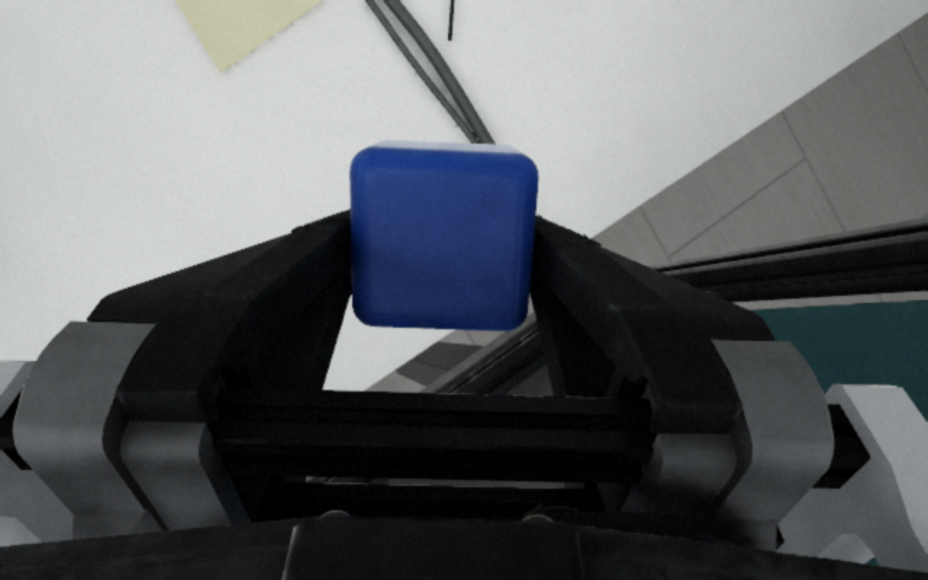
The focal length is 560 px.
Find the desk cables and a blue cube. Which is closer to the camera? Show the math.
Desk cables: at (429, 52), depth ≈ 37.8 cm
Blue cube: at (437, 206), depth ≈ 13.2 cm
Depths: 13.2 < 37.8
Answer: blue cube
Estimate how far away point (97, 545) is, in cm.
6.1
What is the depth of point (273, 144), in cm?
35.3
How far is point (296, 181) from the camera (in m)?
0.355
